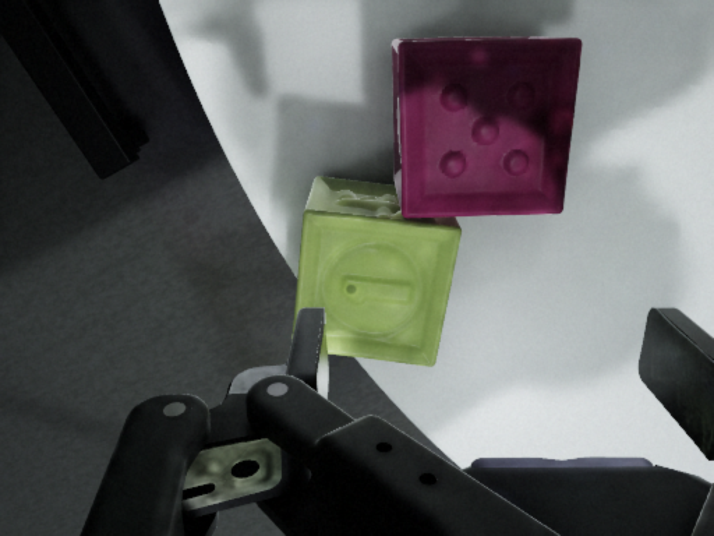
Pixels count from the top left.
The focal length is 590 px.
nearer of point (459,371) and point (98,251) = Point (459,371).
estimated depth of point (601,408) = 28.2 centimetres.
measured depth of the magenta block near (448,99) = 17.9 centimetres.
camera-to-point (677,237) distance = 24.9 centimetres.
distant one of point (94,451), point (21,173) = Point (94,451).
sensor-to-point (255,69) distance = 22.6 centimetres.
point (601,408) to the magenta block near (448,99) dist = 18.0 centimetres.
